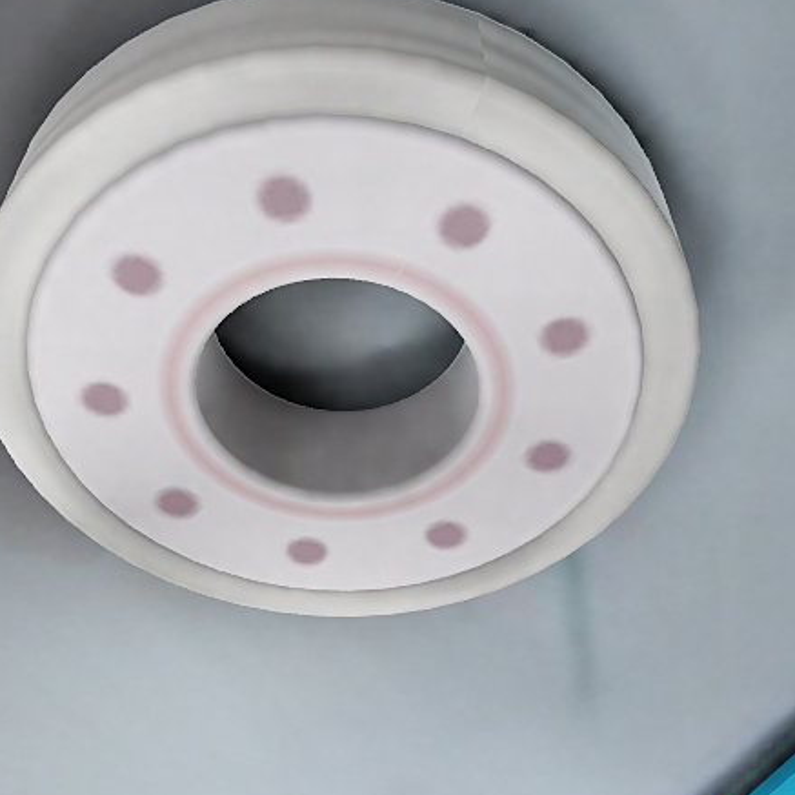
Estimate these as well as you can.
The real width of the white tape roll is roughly 5.1 centimeters.
